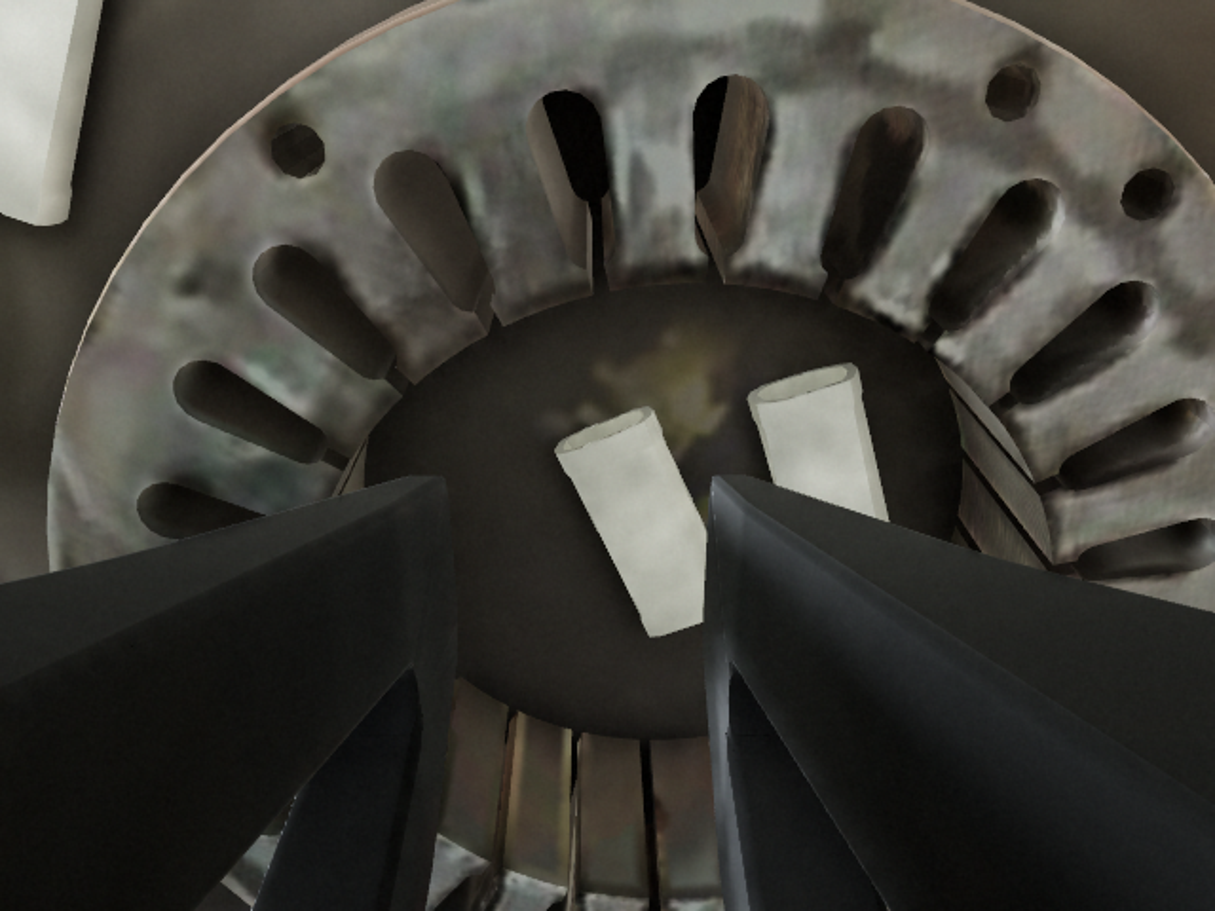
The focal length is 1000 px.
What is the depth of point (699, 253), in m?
0.09
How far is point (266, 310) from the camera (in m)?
0.09
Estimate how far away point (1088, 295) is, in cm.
9.0
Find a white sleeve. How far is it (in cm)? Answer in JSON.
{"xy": [667, 549], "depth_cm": 12.8}
